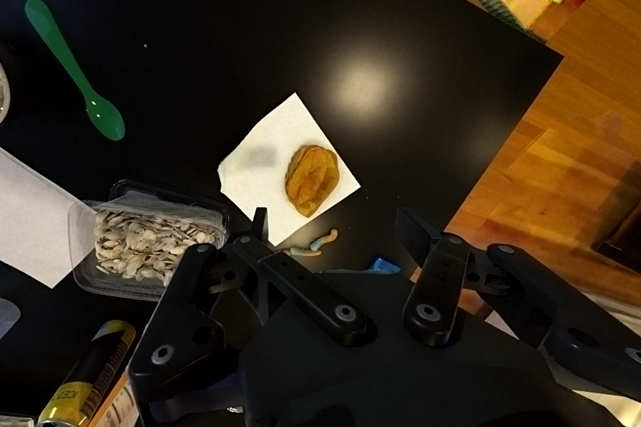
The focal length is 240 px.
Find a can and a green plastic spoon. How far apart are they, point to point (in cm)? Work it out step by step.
Can: at (87, 385), depth: about 32.2 cm
Green plastic spoon: at (108, 116), depth: about 29.4 cm
Difference in the image plane: about 36.2 cm
Depth difference = 32.2 - 29.4 = 2.8 cm
Straight-line distance = sqrt(difference in the image plane^2 + depth difference^2) = sqrt(36.2^2 + 2.8^2) = 36.3 cm
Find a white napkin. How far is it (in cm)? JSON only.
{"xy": [34, 227], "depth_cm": 34.2}
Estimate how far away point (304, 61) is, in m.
0.288
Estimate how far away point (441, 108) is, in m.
0.321
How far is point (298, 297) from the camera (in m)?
0.075
